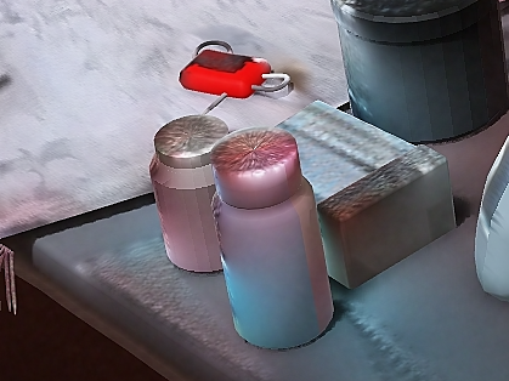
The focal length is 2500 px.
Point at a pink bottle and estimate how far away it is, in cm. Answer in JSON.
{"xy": [293, 312], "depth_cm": 139.2}
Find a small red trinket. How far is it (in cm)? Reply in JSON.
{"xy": [230, 81], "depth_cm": 162.4}
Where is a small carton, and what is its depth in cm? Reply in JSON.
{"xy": [420, 216], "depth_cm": 145.7}
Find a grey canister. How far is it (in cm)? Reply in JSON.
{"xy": [457, 89], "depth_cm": 153.6}
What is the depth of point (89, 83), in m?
1.67
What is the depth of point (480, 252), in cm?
141.6
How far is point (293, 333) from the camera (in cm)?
139.9
